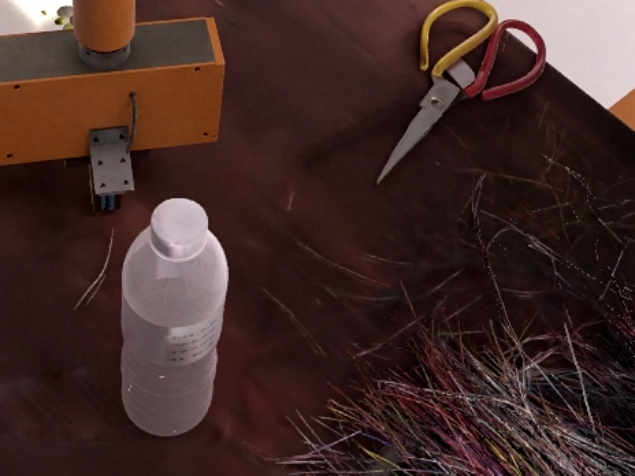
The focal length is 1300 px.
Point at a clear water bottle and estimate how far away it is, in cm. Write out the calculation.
Position in the image: (174, 386)
Edges: (121, 328), (220, 335)
Span in pixels = √((220 - 121)² + (335 - 328)²) = 99 px
Actual span ≈ 6.1 cm
Distance from the camera = focal length · actual span / span in pixels = 1300 · 6.1 / 99 = 80.1 cm
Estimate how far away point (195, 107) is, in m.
0.91
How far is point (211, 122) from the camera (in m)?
0.92
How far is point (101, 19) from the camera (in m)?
0.82
